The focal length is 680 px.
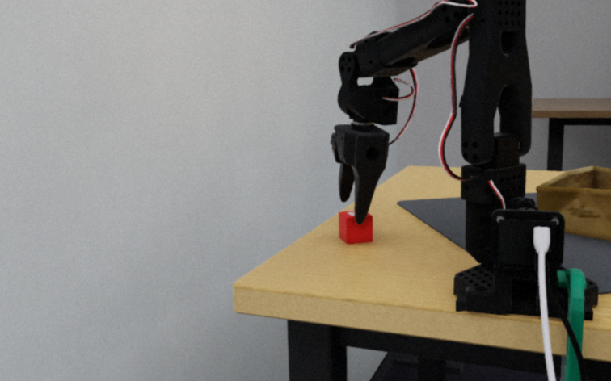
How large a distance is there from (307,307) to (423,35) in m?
0.26

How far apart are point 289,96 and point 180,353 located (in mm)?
532

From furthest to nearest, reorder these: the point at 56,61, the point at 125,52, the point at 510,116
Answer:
the point at 125,52 > the point at 56,61 > the point at 510,116

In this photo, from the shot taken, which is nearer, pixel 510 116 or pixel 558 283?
pixel 558 283

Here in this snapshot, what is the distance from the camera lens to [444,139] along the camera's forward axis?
53.8 centimetres

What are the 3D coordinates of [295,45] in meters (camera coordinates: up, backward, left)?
(0.272, -1.270, 0.019)

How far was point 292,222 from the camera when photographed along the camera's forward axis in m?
1.30

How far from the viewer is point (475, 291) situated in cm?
52.1

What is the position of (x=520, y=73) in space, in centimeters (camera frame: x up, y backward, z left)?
(9.7, -56.0, -17.8)

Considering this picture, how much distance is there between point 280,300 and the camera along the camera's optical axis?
590 mm

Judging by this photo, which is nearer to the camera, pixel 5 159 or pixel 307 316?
pixel 307 316

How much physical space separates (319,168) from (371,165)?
750 millimetres

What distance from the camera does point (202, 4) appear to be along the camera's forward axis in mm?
950

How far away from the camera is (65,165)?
70.8 centimetres

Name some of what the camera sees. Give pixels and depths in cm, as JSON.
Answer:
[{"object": "green clamp", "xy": [575, 278], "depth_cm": 48.3}]

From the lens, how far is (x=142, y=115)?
32.71 inches

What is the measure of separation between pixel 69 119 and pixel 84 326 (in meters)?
0.23

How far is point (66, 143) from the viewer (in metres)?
0.71
